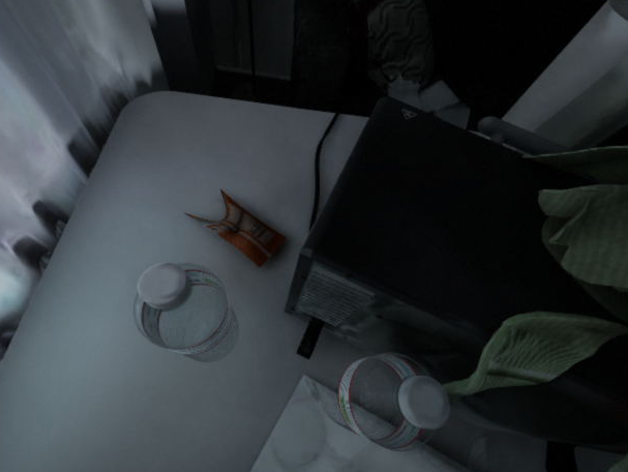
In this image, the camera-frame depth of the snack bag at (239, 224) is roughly 390 mm.
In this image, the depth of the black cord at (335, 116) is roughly 555 mm.
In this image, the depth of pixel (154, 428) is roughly 284 mm.
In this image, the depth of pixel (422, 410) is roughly 155 mm.
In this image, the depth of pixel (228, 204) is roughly 407 mm.
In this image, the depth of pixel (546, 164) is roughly 261 mm.
